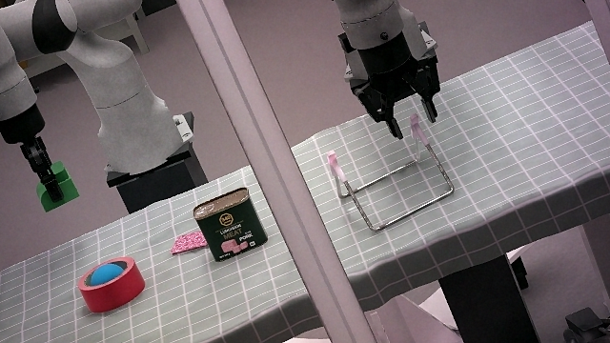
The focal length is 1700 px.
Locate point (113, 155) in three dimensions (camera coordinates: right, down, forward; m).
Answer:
(-0.365, -0.030, 3.252)

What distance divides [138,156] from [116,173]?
0.221ft

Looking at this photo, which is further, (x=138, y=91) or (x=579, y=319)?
(x=579, y=319)

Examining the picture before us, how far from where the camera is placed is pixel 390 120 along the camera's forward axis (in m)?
2.662

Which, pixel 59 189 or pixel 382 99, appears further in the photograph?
pixel 59 189

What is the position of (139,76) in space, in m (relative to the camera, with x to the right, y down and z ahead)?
(-0.312, -0.179, 3.205)

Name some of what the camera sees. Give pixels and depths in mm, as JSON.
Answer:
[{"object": "red tape roll", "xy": [131, 276], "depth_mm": 2758}, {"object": "pink patterned card deck", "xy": [192, 237], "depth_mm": 2875}, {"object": "blue ball", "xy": [111, 271], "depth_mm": 2760}, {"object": "metal wire stand", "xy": [416, 131], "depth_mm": 2675}, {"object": "green toy block", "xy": [61, 174], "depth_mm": 2886}]

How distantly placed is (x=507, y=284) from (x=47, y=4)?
43.33 inches

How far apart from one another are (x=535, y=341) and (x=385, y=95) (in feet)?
3.099

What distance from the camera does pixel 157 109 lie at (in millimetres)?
3231

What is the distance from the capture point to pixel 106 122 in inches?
126.73

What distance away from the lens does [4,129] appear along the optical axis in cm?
284.0

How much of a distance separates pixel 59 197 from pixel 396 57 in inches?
25.95

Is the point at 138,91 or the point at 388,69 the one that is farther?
the point at 138,91

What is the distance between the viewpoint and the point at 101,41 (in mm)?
3202

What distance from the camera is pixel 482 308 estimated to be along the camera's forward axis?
3371 mm

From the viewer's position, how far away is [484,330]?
11.127 feet

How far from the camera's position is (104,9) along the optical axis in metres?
3.103
